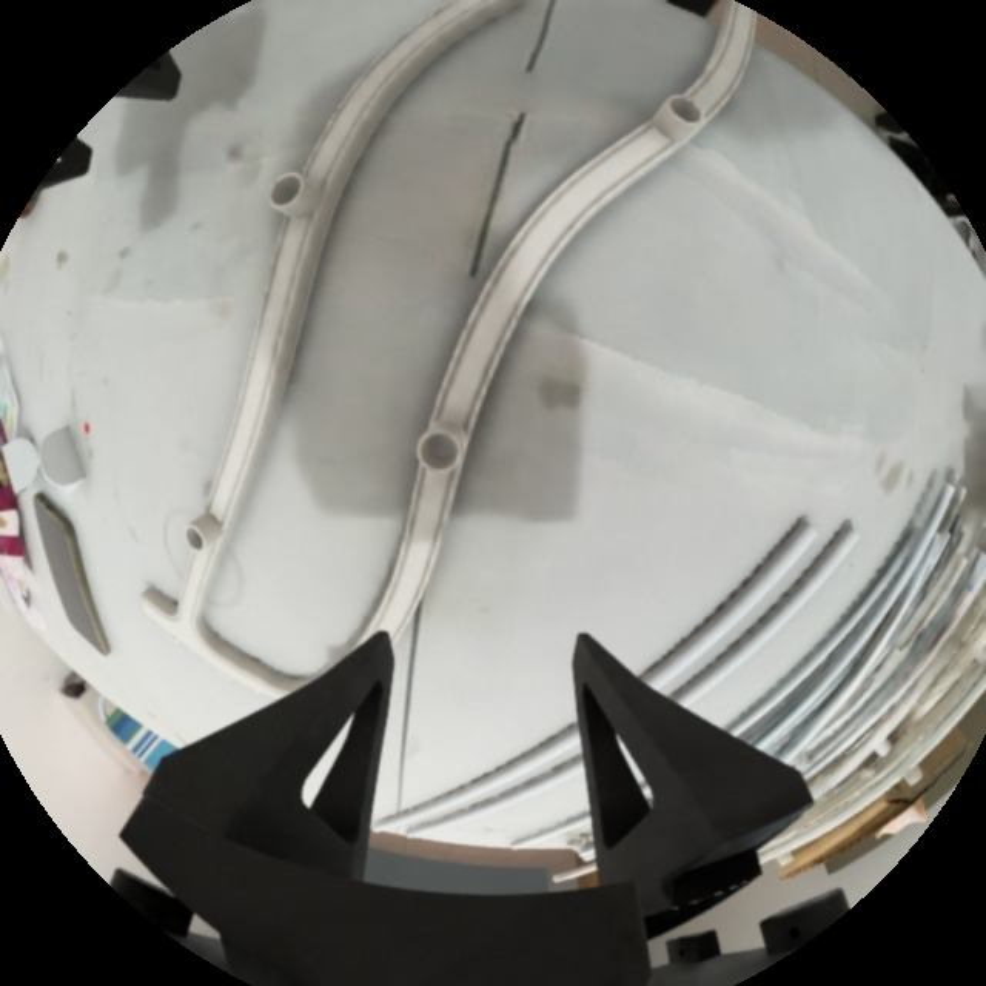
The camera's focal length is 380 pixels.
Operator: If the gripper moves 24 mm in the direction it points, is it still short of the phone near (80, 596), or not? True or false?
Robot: True.
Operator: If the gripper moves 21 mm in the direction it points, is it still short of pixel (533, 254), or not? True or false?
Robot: True.
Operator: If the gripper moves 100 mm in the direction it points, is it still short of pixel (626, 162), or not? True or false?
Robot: False.
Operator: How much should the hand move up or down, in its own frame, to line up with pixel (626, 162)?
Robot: 153 mm up.
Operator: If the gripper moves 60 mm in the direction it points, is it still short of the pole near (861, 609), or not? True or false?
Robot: False.
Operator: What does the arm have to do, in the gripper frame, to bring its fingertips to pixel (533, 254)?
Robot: 16 mm to the right, 114 mm up, 44 mm forward.
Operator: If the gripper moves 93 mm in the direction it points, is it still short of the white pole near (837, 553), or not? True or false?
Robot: False.
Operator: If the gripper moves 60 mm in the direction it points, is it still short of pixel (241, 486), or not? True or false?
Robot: False.
